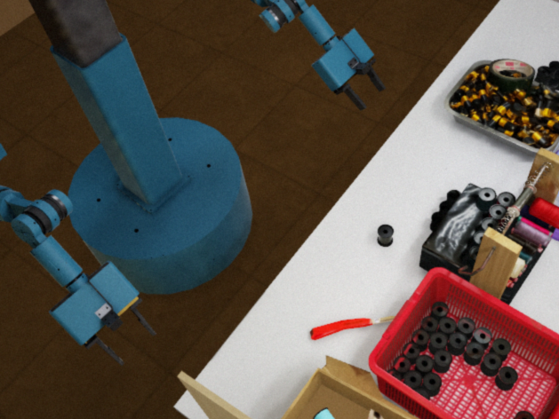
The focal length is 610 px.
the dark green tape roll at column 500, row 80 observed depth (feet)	4
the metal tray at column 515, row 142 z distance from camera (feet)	4
